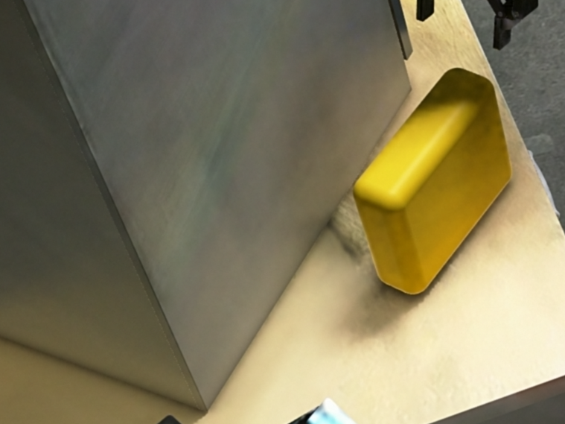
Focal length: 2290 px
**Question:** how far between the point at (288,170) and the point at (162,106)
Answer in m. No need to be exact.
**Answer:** 0.3

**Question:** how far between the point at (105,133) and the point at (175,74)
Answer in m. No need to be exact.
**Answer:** 0.1

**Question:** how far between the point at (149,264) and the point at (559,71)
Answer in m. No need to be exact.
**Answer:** 1.7

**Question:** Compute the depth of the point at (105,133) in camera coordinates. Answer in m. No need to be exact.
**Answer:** 2.0

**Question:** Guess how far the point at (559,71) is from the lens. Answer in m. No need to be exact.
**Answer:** 3.7

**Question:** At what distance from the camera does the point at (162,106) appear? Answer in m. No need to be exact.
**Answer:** 2.1

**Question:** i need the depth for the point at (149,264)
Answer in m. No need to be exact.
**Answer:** 2.1

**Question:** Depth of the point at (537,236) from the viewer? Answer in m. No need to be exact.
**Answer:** 2.4

